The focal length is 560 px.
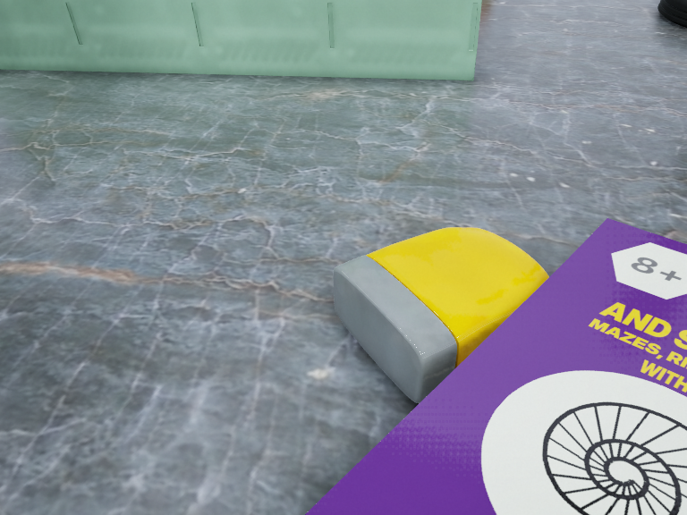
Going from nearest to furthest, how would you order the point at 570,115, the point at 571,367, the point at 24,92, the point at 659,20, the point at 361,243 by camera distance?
the point at 571,367 < the point at 361,243 < the point at 570,115 < the point at 24,92 < the point at 659,20

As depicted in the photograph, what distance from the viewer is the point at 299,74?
1.106ft

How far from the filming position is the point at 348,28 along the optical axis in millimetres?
315

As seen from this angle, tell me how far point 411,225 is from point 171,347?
0.10 m

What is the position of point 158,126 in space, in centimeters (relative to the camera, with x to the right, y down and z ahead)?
(-9.6, -6.8, 29.2)

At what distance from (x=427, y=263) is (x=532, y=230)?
0.227 ft

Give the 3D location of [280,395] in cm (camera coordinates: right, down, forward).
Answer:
(-1.7, 3.8, 15.3)

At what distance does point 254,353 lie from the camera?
166 mm

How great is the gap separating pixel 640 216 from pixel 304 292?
5.13 inches

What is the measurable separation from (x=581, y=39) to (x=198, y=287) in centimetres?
31.4

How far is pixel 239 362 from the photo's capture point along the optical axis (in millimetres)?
163

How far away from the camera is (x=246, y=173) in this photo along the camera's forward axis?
0.821 feet

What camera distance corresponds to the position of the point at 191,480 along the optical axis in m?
0.14

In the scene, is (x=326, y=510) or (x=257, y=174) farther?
(x=257, y=174)

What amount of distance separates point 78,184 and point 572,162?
0.22 m

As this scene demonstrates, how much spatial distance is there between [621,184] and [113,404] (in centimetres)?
20.5

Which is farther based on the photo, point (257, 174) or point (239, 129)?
point (239, 129)

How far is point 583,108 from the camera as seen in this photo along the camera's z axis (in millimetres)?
287

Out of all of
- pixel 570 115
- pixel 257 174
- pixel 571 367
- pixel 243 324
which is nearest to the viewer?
pixel 571 367

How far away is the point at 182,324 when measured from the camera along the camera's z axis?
0.18 meters

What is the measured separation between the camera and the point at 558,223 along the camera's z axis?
210mm

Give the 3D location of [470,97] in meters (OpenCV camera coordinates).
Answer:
(0.069, -0.087, 0.304)
